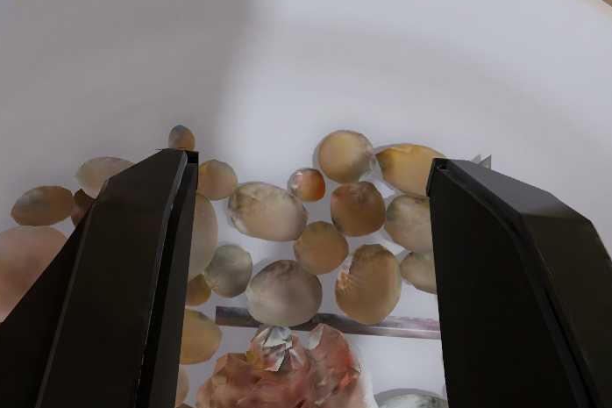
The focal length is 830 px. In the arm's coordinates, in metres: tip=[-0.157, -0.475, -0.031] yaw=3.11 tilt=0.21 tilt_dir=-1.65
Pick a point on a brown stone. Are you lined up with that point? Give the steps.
Brown stone: pixel (353, 154)
Where the gripper would land: (310, 105)
Gap right in the image: about 0.007 m
Gap up in the image: about -0.007 m
Image right, in the arm's axes = (cos(yaw), sin(yaw)) = (cos(3.11), sin(3.11)) = (-1.000, 0.032)
Image up, in the arm's axes = (-sin(yaw), cos(yaw)) = (-0.032, -1.000)
Move = gap right * image right + gap up * image up = 0.007 * (-1.000, 0.032) + (-0.007) * (-0.032, -1.000) = (-0.007, 0.007) m
New position = tip + move = (-0.157, -0.475) + (-0.007, 0.007) = (-0.164, -0.468) m
Distance to move = sqrt((-0.007)^2 + 0.007^2) = 0.010 m
Lined up (within 0.02 m)? 0.010 < 0.02, so yes
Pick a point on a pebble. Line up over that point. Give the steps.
Pebble: pixel (366, 200)
Where the gripper would land: (310, 105)
Gap right in the image: about 0.010 m
Gap up in the image: about -0.014 m
Image right, in the arm's axes = (cos(yaw), sin(yaw)) = (cos(3.11), sin(3.11)) = (-1.000, 0.032)
Image up, in the arm's axes = (-sin(yaw), cos(yaw)) = (-0.032, -1.000)
Move = gap right * image right + gap up * image up = 0.010 * (-1.000, 0.032) + (-0.014) * (-0.032, -1.000) = (-0.010, 0.014) m
New position = tip + move = (-0.157, -0.475) + (-0.010, 0.014) = (-0.167, -0.461) m
Distance to move = sqrt((-0.010)^2 + 0.014^2) = 0.017 m
Lined up to begin with (within 0.02 m)? 0.017 < 0.02, so yes
